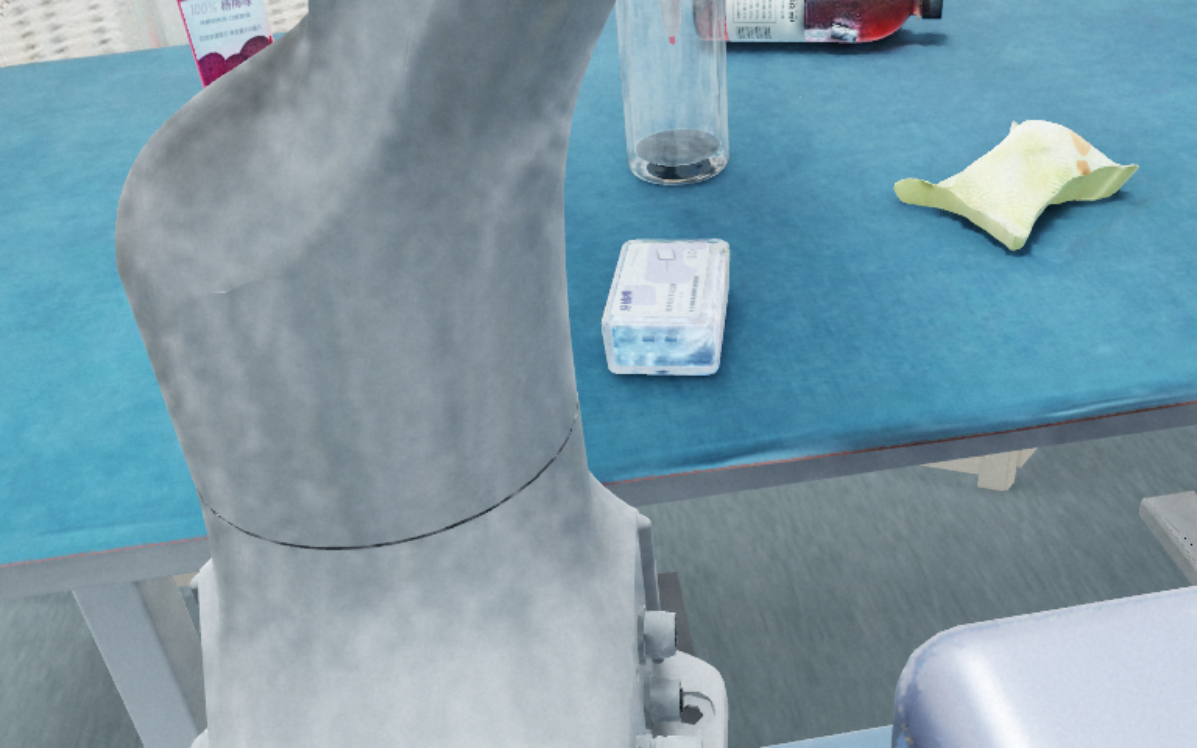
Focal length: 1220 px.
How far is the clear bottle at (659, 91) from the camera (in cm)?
77.4
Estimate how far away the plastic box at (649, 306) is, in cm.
61.0
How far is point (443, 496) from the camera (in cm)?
30.1
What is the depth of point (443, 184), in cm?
25.6
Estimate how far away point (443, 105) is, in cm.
24.3
